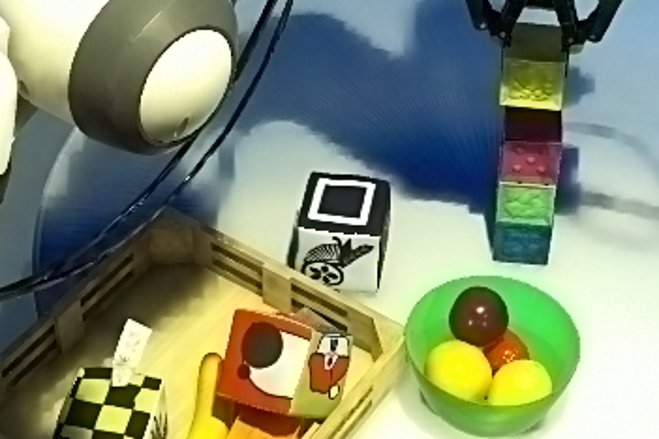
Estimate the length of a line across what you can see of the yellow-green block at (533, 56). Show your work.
True size ≈ 7.5 cm
Edge pixels: (529, 108), (537, 24)
Size in pixels = √((537 - 529)² + (108 - 24)²) = 84 px
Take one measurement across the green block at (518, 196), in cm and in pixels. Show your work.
True size ≈ 5.5 cm
Edge pixels: (496, 195), (553, 199)
Size in pixels = √((553 - 496)² + (199 - 195)²) = 57 px
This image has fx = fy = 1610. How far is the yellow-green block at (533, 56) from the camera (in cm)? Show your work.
Distance = focal length · true size / size in pixels = 1610 · 7.5 / 84 = 143.8 cm
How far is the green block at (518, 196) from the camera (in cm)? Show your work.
Distance = focal length · true size / size in pixels = 1610 · 5.5 / 57 = 155.4 cm
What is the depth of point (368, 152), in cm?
169.6
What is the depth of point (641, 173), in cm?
169.6
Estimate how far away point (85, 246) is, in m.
1.19
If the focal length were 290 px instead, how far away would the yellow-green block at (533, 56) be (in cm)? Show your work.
Distance = focal length · true size / size in pixels = 290 · 7.5 / 84 = 25.9 cm
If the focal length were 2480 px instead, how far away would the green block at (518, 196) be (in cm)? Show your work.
Distance = focal length · true size / size in pixels = 2480 · 5.5 / 57 = 239.3 cm
